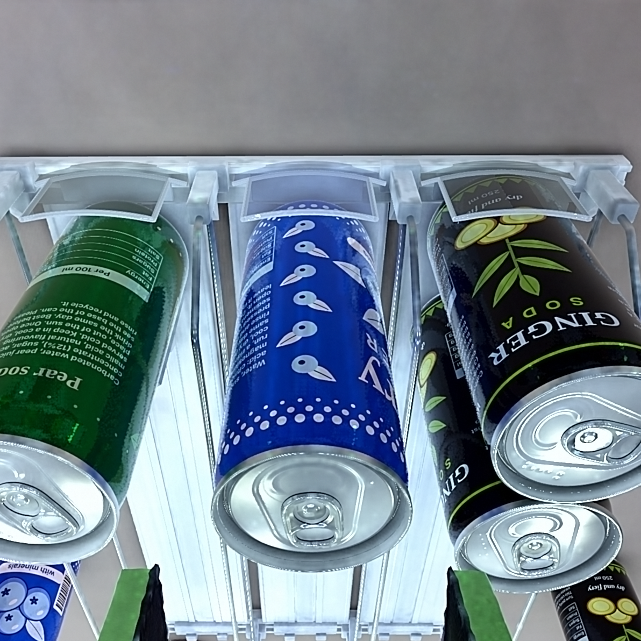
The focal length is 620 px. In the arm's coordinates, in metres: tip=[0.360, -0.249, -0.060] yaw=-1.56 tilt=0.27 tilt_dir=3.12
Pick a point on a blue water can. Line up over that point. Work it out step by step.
Blue water can: pixel (318, 309)
Spot straight below the gripper: (302, 500)
Offset right in the image ≈ 0.004 m
Offset up in the image ≈ 0.022 m
Image right, in the arm's axes = (cos(yaw), sin(yaw)) = (cos(-1.56), sin(-1.56)) = (0.011, -1.000)
Image up, in the arm's axes = (-sin(yaw), cos(yaw)) = (1.000, 0.011)
Move = offset right × image right + offset up × image up = 0.004 × (0.011, -1.000) + 0.022 × (1.000, 0.011) = (0.022, -0.004) m
Target = tip + move = (0.360, -0.249) + (0.022, -0.004) = (0.382, -0.253) m
Length of the move = √(0.022² + (-0.004)²) = 0.022 m
Lined up before moving (within 0.02 m)? 0.022 ≥ 0.02, so no
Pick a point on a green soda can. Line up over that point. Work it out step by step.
Green soda can: pixel (67, 369)
Spot straight below the gripper: (302, 500)
Offset right in the image ≈ -0.064 m
Offset up in the image ≈ 0.021 m
Image right, in the arm's axes = (cos(yaw), sin(yaw)) = (cos(-1.56), sin(-1.56)) = (0.011, -1.000)
Image up, in the arm's axes = (-sin(yaw), cos(yaw)) = (1.000, 0.011)
Move = offset right × image right + offset up × image up = -0.064 × (0.011, -1.000) + 0.021 × (1.000, 0.011) = (0.020, 0.064) m
Target = tip + move = (0.360, -0.249) + (0.020, 0.064) = (0.380, -0.185) m
Length of the move = √(0.020² + 0.064²) = 0.067 m
Lined up before moving (within 0.02 m)? 0.067 ≥ 0.02, so no
